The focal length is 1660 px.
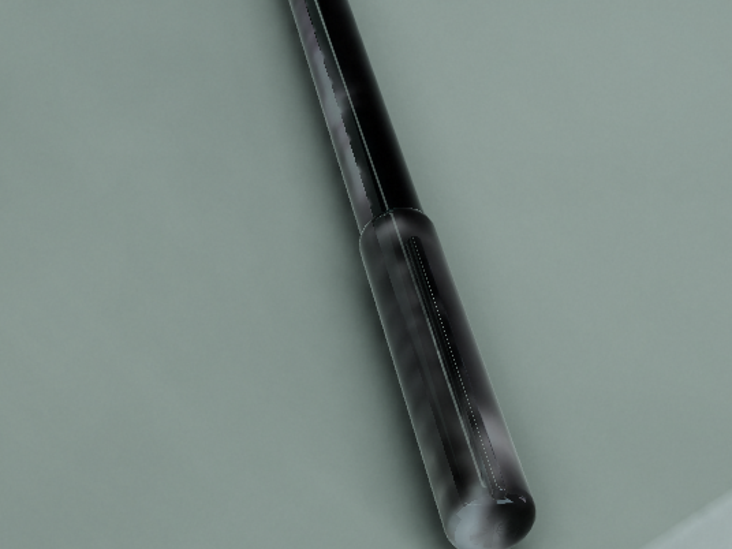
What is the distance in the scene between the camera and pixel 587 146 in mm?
301

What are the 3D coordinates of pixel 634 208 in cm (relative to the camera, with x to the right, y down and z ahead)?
(4.7, -1.1, 28.8)

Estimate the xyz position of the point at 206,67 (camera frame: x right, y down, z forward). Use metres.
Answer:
(-0.030, -0.039, 0.314)

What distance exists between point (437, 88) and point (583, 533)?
109mm

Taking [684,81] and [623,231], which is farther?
[684,81]

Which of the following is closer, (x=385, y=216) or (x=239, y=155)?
(x=385, y=216)

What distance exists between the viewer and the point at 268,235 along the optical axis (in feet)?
0.912

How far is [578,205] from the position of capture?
0.944 ft

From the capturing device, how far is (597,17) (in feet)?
1.095

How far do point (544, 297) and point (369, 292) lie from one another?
0.028 metres

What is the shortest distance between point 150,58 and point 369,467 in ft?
0.363

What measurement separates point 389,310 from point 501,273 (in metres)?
0.030

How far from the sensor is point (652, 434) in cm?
24.7

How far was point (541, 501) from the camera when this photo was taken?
0.236m

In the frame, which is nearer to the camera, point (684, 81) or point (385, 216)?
point (385, 216)

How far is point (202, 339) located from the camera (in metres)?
0.258

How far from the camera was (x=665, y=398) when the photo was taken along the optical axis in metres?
0.253
